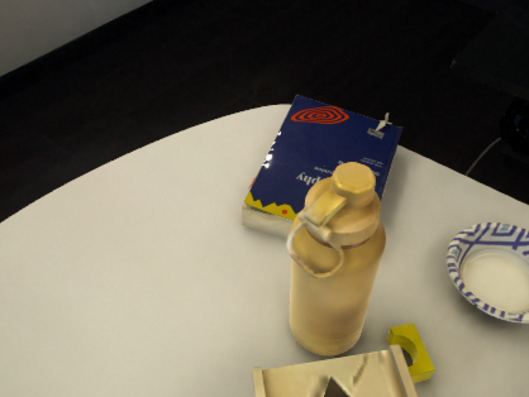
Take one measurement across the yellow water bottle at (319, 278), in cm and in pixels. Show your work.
Actual size ≈ 8.7 cm
Edges: (291, 271), (371, 293)
Size in pixels = sqrt((371 - 291)^2 + (293 - 271)^2) = 83 px
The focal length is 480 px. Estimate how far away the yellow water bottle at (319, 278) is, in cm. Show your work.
Distance from the camera = focal length * actual size / size in pixels = 480 * 8.7 / 83 = 50.3 cm
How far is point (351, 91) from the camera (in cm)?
213.2
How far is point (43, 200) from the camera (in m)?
0.767
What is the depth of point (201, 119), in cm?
204.7
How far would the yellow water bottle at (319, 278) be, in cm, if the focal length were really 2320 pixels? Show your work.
Distance from the camera = focal length * actual size / size in pixels = 2320 * 8.7 / 83 = 243.2 cm
